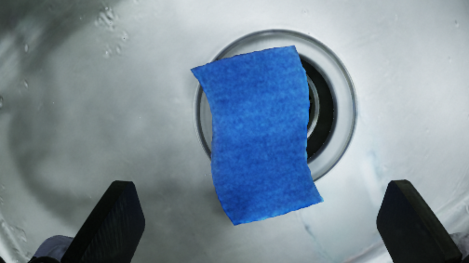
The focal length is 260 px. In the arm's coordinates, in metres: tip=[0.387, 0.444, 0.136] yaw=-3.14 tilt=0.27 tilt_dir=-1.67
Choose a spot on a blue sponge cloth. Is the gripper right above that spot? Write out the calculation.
Blue sponge cloth: at (259, 112)
Spot straight below the gripper: (254, 144)
Error right in the image ≈ 0.002 m
Error up in the image ≈ 0.020 m
Image right, in the arm's axes = (cos(yaw), sin(yaw)) = (cos(-3.14), sin(-3.14)) = (-1.000, -0.002)
Image up, in the arm's axes = (-sin(yaw), cos(yaw)) = (0.002, -1.000)
Move = error right × image right + error up × image up = 0.002 × (-1.000, -0.002) + 0.020 × (0.002, -1.000) = (-0.002, -0.020) m
Target = tip + move = (0.387, 0.444) + (-0.002, -0.020) = (0.385, 0.424) m
Length of the move = √((-0.002)² + (-0.020)²) = 0.02010 m
Lined up (within 0.02 m)? 0.02010 ≥ 0.02, so no
